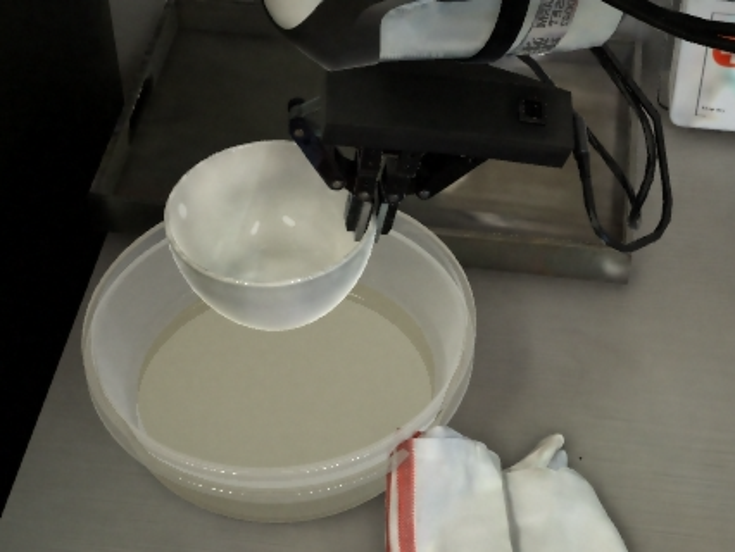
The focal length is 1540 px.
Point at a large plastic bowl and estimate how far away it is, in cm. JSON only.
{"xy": [375, 476], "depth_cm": 96.4}
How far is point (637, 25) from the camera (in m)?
1.319
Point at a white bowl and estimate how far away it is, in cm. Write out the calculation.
Pixel: (275, 259)
Opposite edges: (188, 171), (343, 299)
Apparent span = √((343 - 188)² + (299 - 171)²) = 201 px
True span ≈ 13.2 cm
Depth = focal length · true span / apparent span = 1540 · 13.2 / 201 = 101.1 cm
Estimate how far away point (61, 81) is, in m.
1.264
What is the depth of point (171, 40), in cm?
135.2
